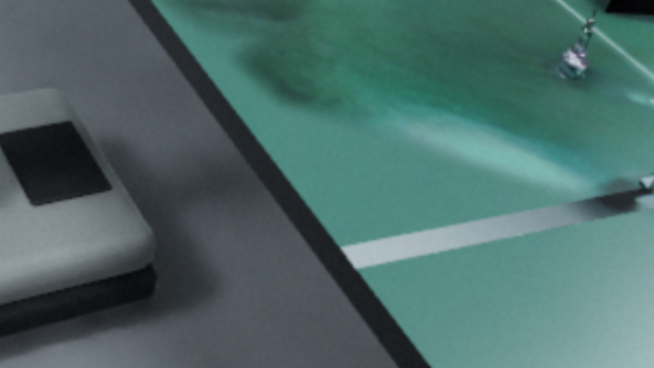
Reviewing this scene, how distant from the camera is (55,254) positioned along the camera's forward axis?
6.072ft

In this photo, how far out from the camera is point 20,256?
1.826m

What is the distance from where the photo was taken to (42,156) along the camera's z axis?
6.586 feet

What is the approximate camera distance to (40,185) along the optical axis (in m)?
1.951

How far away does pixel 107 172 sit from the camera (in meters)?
2.030

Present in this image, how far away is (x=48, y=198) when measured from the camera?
1932 millimetres

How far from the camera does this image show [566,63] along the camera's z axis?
1.512 metres

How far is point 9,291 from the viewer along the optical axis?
5.953 ft

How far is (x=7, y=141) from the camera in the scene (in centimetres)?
201.8
